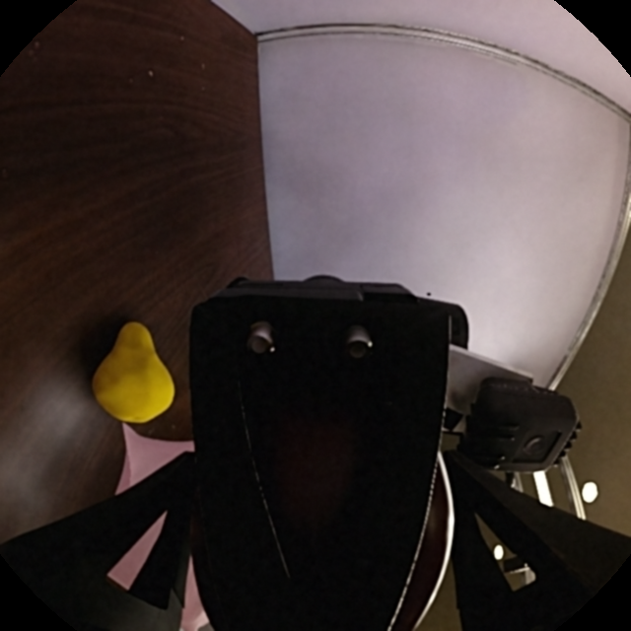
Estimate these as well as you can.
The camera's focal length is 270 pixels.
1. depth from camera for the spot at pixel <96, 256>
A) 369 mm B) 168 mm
B
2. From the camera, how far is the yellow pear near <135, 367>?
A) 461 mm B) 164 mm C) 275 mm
B
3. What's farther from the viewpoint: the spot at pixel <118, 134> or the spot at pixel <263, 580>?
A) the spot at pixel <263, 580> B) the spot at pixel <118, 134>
B
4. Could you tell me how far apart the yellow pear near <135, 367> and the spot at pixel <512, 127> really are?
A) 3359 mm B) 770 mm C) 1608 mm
B
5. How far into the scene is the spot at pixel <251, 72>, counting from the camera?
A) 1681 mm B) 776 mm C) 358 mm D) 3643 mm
C
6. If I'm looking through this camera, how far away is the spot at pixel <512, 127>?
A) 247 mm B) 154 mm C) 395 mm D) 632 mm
C
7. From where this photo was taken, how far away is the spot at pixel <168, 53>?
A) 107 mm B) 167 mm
B
